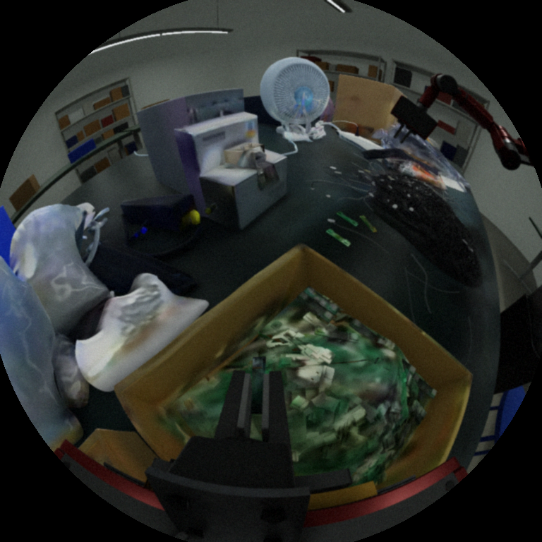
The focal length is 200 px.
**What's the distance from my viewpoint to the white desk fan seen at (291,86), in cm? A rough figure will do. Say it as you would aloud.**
Forty-three centimetres

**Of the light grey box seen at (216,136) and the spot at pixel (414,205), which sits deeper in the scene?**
The spot at pixel (414,205)

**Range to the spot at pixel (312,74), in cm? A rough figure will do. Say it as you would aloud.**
Forty centimetres

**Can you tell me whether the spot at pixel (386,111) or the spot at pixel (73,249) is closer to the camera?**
The spot at pixel (73,249)

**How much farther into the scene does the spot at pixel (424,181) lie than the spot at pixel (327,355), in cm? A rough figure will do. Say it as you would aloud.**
Thirty centimetres

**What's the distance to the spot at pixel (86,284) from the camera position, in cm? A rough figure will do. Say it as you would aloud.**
Eighteen centimetres

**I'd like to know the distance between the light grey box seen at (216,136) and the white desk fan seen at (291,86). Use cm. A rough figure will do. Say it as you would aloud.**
Fifty centimetres

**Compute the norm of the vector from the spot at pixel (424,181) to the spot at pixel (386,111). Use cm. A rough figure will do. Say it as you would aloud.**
Thirty-nine centimetres

